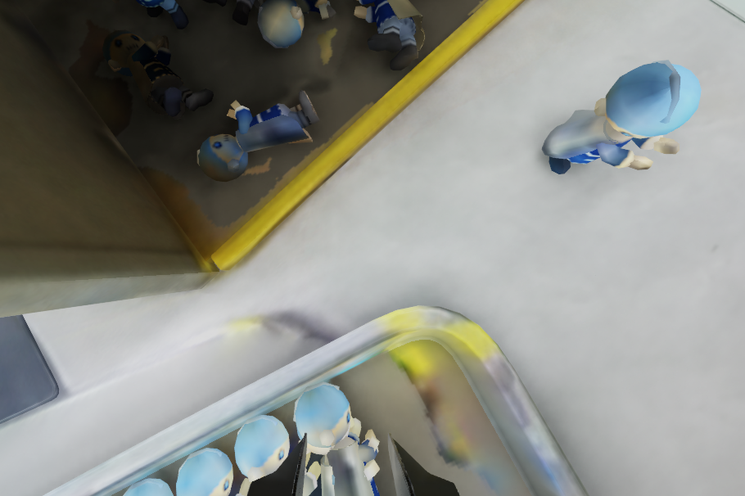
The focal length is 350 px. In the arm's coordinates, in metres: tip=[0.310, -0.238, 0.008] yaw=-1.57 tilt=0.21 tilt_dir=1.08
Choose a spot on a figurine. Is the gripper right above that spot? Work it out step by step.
Figurine: pixel (327, 480)
Where the gripper would land: (361, 391)
Offset right in the picture ≈ -0.011 m
Offset up in the picture ≈ -0.026 m
Picture right, in the arm's axes = (cos(yaw), sin(yaw)) = (cos(-1.57), sin(-1.57)) = (0.001, -1.000)
Picture up, in the arm's axes = (-sin(yaw), cos(yaw)) = (1.000, 0.001)
Move = offset right × picture right + offset up × picture up = -0.011 × (0.001, -1.000) + (-0.026) × (1.000, 0.001) = (-0.026, 0.011) m
Goal = tip + move = (0.310, -0.238) + (-0.026, 0.011) = (0.284, -0.227) m
Distance to move = √((-0.026)² + 0.011²) = 0.028 m
Lined up (within 0.02 m)? 0.028 ≥ 0.02, so no
